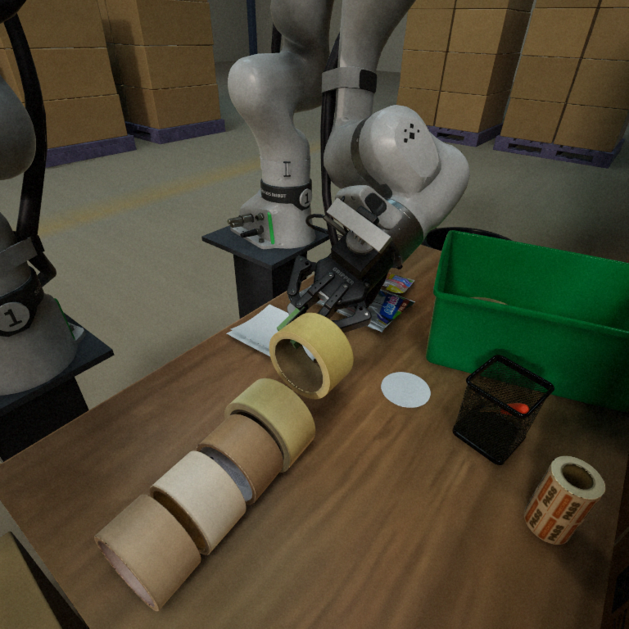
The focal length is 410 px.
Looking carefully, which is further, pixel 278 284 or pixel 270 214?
pixel 278 284

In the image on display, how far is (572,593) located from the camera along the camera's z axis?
1.286 feet

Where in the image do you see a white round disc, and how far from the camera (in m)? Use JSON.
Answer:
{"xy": [412, 388], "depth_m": 0.609}

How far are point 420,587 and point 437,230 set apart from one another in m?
1.012

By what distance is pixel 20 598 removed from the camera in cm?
60.3

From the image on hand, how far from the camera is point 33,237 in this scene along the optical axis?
54.2 centimetres

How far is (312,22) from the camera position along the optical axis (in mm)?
715

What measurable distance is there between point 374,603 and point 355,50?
26.52 inches

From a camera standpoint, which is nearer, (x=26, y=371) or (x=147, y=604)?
(x=147, y=604)

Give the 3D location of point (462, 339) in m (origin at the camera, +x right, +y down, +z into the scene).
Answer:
(0.221, 0.037, 0.607)

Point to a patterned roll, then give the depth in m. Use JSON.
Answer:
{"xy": [559, 487], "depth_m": 0.392}

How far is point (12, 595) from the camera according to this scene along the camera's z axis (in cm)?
60.5

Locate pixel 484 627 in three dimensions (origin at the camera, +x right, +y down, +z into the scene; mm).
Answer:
(154, 283, 368)

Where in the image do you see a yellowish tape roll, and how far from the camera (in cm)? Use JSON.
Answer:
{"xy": [316, 326], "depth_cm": 48.5}

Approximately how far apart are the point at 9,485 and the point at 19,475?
1.3cm

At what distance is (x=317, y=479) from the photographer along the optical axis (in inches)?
19.08

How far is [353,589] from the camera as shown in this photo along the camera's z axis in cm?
39.0

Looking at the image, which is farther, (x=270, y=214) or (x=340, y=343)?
(x=270, y=214)

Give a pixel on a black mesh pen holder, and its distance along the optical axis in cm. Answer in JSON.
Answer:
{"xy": [479, 443], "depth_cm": 51.3}

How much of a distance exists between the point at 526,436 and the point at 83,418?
1.958ft

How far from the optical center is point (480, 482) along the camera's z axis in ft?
1.595
